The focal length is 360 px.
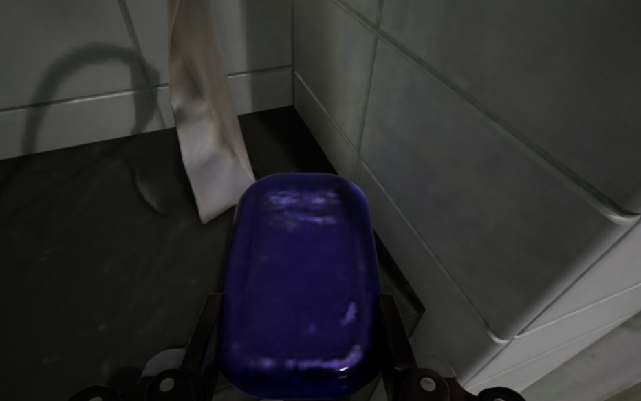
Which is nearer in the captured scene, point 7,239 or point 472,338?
point 472,338

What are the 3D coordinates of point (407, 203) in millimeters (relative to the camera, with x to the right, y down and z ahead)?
(43, 2, 180)

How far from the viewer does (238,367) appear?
0.410 feet

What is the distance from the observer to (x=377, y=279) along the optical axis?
0.153 m

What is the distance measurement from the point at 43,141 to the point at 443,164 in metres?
0.279

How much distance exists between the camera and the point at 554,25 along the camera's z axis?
0.300ft

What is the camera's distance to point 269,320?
0.137 metres

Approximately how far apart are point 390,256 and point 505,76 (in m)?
0.124

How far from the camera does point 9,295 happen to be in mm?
181

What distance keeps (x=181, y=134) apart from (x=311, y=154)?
0.388 feet

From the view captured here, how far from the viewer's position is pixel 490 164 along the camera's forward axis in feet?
0.403

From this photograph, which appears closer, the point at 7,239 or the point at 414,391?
the point at 414,391

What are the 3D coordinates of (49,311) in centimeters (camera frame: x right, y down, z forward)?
(-13.7, 5.6, 17.7)

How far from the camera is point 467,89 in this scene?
0.124 meters

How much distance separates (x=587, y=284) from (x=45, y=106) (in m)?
0.318

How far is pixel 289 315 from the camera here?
0.138 metres

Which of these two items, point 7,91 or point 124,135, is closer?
point 7,91
